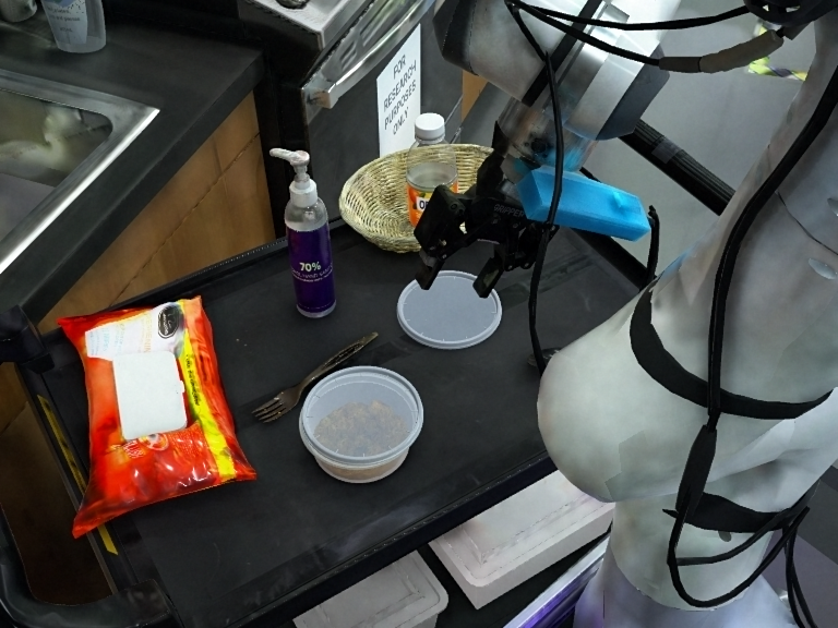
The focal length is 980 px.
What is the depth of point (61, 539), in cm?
132.6
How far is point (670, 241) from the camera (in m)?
2.438
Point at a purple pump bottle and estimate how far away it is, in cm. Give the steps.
Location: (302, 256)
Opposite edges: (290, 259), (331, 255)
Apparent span = √((331 - 290)² + (259 - 255)²) = 41 px
Actual span ≈ 4.4 cm
Depth = focal length × actual span / apparent span = 980 × 4.4 / 41 = 105.2 cm
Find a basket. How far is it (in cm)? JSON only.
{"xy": [402, 225], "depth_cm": 121.9}
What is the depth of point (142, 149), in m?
1.281
